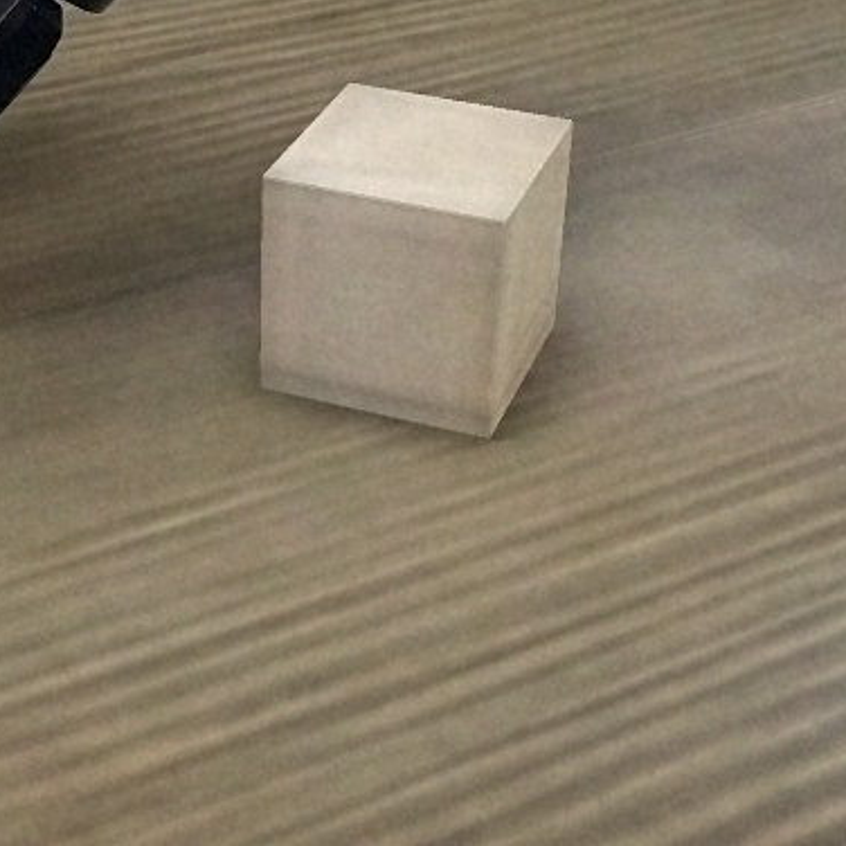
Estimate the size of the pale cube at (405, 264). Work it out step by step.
True span: about 3.9 cm
Opposite edges: (380, 416), (434, 97)
Span in pixels = sqrt((434 - 380)^2 + (416 - 97)^2) = 324 px
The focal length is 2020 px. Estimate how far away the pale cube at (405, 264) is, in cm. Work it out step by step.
Distance = focal length * true span / span in pixels = 2020 * 3.9 / 324 = 24.3 cm
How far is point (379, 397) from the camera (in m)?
0.23
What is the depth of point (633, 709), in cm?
19.1
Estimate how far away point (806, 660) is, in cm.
19.8
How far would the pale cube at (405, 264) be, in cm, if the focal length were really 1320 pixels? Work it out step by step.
Distance = focal length * true span / span in pixels = 1320 * 3.9 / 324 = 15.9 cm
